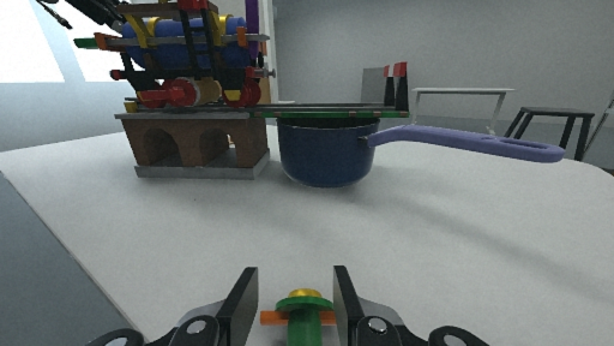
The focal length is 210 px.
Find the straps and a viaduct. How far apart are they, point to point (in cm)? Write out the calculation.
Straps: at (162, 11), depth ~ 24.6 cm
Viaduct: at (190, 138), depth ~ 32.9 cm
Offset in the image plane ~ 13.9 cm
Depth offset = 32.9 - 24.6 = 8.3 cm
Total distance = sqrt(offset in the image plane**2 + depth offset**2) = sqrt(13.9**2 + 8.3**2) = 16.2 cm
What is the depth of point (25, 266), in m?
1.13
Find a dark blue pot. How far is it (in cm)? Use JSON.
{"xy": [319, 148], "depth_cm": 27.9}
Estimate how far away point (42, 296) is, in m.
0.97
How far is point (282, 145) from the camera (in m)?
0.32
